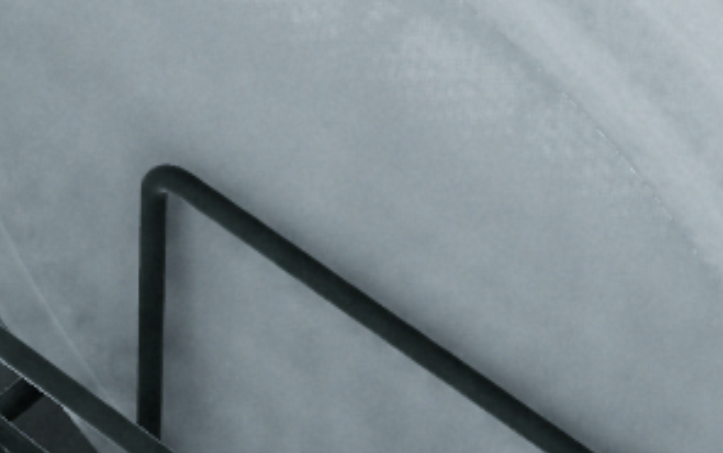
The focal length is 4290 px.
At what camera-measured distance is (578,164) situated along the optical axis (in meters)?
0.398

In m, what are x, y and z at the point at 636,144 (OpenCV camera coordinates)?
(0.025, -0.007, 0.386)

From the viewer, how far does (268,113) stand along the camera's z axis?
43.2 centimetres

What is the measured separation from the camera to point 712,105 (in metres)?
0.377

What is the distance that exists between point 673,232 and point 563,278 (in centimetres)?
2.1

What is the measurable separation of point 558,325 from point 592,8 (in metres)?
0.048

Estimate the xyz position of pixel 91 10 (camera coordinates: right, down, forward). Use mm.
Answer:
(-28, -22, 444)

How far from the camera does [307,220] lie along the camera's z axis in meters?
0.440

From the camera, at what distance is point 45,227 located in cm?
48.4

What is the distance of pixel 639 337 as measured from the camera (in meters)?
0.409

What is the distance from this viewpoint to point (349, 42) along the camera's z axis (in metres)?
0.412

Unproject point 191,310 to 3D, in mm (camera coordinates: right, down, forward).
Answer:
(-19, 9, 471)

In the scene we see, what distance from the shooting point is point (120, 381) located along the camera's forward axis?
0.492m

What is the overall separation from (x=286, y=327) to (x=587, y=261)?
5.9cm

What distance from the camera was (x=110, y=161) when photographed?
1.517ft
